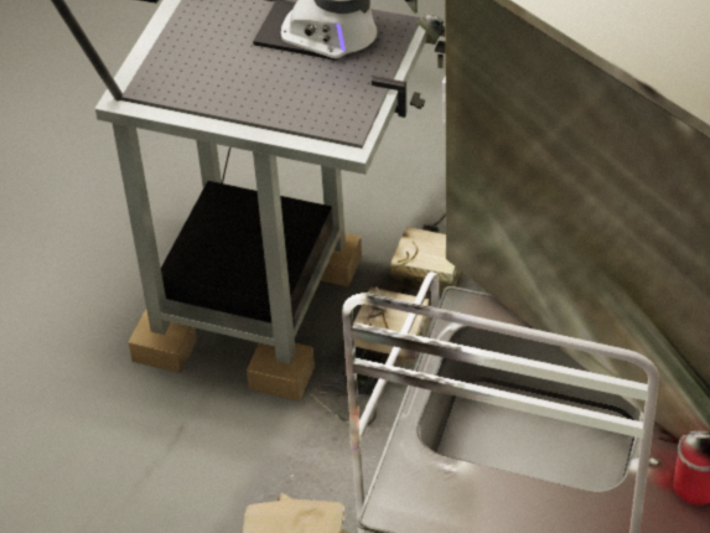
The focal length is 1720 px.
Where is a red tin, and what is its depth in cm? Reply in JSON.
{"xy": [694, 484], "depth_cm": 302.4}
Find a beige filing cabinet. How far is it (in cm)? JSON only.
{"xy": [709, 217], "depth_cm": 276.6}
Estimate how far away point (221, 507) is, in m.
4.186
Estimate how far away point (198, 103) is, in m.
3.912
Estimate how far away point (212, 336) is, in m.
4.589
